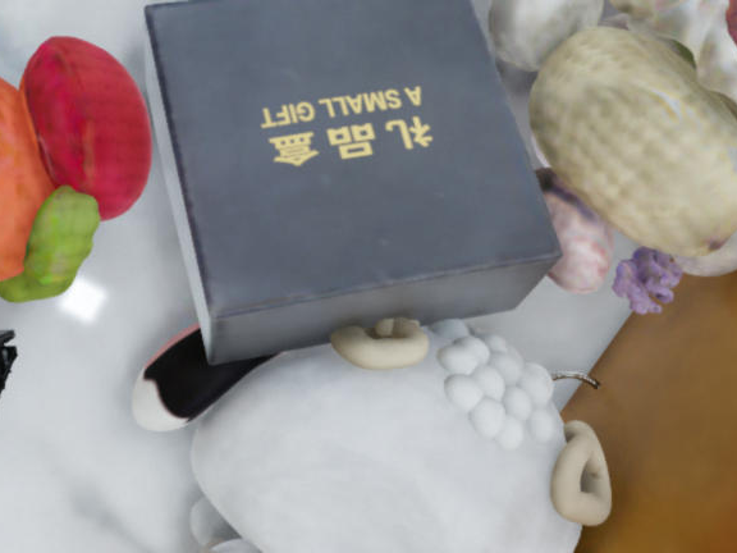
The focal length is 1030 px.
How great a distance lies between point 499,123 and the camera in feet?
0.720

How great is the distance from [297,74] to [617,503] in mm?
121

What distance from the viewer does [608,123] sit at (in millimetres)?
211

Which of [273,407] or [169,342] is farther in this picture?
[169,342]

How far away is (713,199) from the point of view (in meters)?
0.212

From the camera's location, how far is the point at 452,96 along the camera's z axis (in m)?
0.220

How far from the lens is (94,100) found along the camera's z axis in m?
0.173

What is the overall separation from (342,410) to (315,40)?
7.9 centimetres

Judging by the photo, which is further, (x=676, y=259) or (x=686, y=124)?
(x=676, y=259)

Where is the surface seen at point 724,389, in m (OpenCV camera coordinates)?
(0.080, 0.025, 0.234)

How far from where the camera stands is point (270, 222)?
0.202 metres

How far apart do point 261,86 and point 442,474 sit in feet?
0.287

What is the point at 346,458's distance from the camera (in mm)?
205

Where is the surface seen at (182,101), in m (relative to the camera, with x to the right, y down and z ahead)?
(-0.038, -0.036, 0.209)

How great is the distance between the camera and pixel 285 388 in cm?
21.2

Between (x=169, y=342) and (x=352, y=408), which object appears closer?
(x=352, y=408)

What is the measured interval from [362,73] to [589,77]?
47 millimetres
